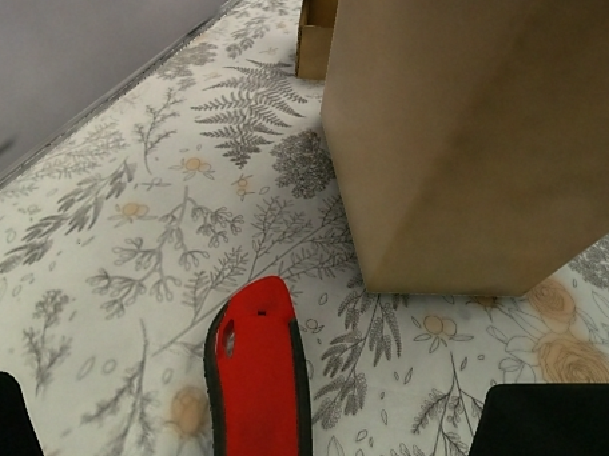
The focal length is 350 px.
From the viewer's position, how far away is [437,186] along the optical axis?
136 mm

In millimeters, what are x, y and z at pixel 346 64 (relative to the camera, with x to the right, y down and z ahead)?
(26, -105, 218)

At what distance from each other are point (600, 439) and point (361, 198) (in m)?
0.18

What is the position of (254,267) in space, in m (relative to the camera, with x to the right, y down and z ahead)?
(-0.032, 0.024, 0.214)

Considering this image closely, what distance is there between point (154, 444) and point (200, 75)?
0.30m

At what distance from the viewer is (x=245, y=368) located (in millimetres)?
134

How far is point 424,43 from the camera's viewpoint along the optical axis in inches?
5.06

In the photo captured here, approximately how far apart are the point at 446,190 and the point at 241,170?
161 mm

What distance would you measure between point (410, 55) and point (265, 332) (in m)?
0.13

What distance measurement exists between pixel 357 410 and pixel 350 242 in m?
0.10

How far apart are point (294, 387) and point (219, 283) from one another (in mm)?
90

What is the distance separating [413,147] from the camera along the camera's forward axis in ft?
0.47

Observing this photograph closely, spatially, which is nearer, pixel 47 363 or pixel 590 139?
pixel 590 139

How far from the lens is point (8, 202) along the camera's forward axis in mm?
220

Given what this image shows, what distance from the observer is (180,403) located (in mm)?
168

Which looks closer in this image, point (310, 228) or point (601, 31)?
point (601, 31)

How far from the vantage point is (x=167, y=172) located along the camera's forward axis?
9.82 inches

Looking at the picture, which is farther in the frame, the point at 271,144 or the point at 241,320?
the point at 271,144

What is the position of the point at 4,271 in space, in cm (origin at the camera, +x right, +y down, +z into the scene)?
(-18.2, 2.6, 19.3)

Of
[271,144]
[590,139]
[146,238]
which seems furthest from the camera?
[271,144]

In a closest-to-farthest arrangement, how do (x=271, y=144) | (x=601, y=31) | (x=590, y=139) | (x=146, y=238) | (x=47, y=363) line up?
(x=601, y=31) → (x=590, y=139) → (x=47, y=363) → (x=146, y=238) → (x=271, y=144)

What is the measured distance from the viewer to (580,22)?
88 mm

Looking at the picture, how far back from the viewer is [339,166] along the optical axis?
0.816 feet
